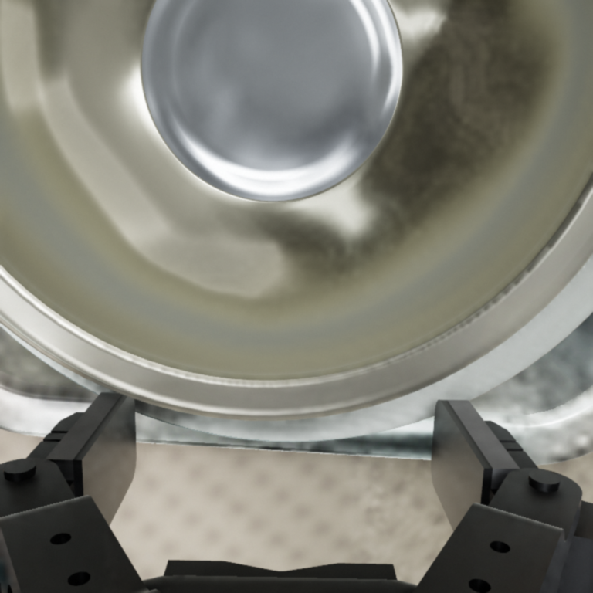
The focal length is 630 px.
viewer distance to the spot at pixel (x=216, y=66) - 6 inches
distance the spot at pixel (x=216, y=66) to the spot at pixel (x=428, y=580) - 5 inches
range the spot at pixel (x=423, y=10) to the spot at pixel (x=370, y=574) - 5 inches
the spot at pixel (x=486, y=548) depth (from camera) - 3 inches
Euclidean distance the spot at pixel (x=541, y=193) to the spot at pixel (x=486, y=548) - 3 inches
